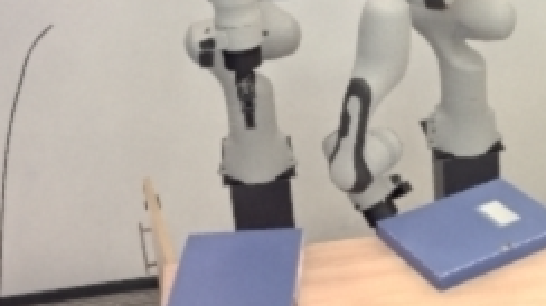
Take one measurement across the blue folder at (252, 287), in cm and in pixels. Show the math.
Real size ≈ 24.1 cm
Edge pixels: (170, 292), (299, 285)
Size in pixels = sqrt((299 - 170)^2 + (292 - 285)^2) = 129 px
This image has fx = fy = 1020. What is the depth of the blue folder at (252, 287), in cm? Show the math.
Distance = focal length * real size / size in pixels = 1020 * 24.1 / 129 = 190.6 cm
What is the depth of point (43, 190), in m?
3.300
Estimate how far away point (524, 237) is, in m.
2.031
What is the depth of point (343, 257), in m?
2.058
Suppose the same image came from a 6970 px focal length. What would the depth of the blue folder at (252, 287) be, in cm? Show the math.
Distance = focal length * real size / size in pixels = 6970 * 24.1 / 129 = 1302.1 cm
